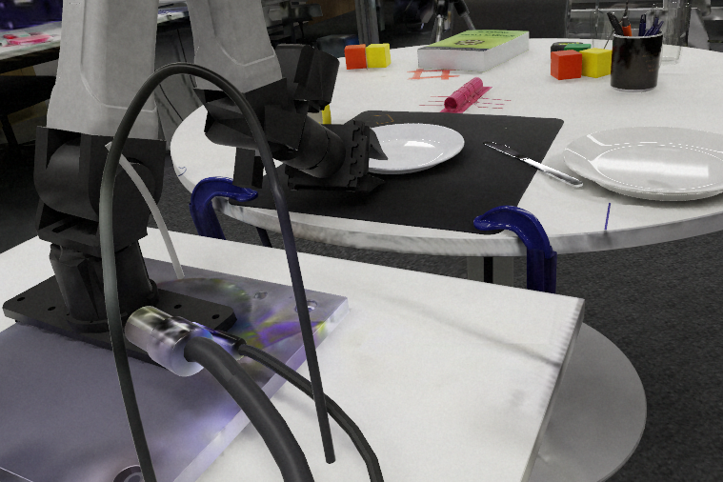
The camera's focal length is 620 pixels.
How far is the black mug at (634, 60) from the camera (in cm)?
110.6
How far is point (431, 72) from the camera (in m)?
1.42
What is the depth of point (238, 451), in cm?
38.7
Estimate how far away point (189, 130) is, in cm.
112.9
